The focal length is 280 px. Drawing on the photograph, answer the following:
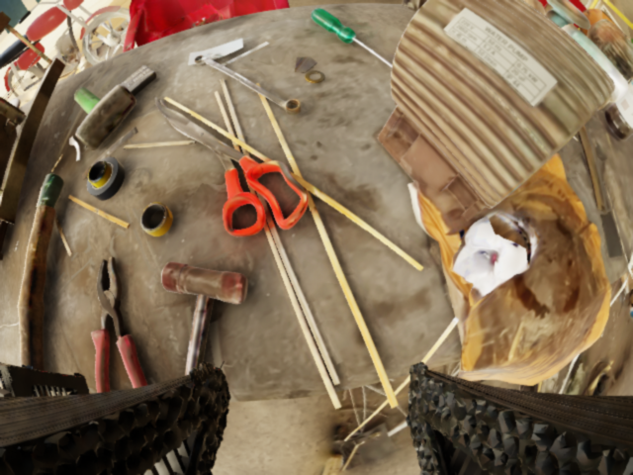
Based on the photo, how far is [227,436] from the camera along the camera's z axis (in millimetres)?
423

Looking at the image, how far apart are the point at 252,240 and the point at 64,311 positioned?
0.269 metres

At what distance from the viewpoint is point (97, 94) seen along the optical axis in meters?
0.362

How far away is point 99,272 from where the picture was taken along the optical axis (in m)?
0.254

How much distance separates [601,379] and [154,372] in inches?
41.55

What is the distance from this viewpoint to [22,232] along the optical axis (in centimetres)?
28.1

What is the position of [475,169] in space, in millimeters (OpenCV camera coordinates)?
(133, -57, 208)

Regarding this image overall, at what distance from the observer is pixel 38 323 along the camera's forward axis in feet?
0.730

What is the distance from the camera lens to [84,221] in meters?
0.287

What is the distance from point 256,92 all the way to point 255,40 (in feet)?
0.455

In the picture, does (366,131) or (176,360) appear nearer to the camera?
(176,360)

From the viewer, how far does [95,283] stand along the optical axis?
0.857ft

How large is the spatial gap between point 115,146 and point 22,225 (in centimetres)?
22.6

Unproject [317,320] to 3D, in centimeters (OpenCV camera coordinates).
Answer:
(0.1, 7.6, 25.4)

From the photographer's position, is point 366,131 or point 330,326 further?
point 366,131

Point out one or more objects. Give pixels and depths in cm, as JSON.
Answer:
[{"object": "crumpled white paper", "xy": [481, 246], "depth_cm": 23.4}, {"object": "black tape roll", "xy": [116, 165], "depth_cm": 29.0}, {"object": "long stick", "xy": [329, 386], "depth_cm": 23.3}, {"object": "red-handled scissors", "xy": [186, 126], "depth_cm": 31.9}, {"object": "ribbed brown motor", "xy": [461, 93], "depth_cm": 17.7}, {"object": "small hammer", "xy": [206, 278], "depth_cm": 24.0}]

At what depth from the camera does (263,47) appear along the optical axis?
37.8 cm

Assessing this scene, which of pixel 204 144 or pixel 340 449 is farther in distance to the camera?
pixel 340 449
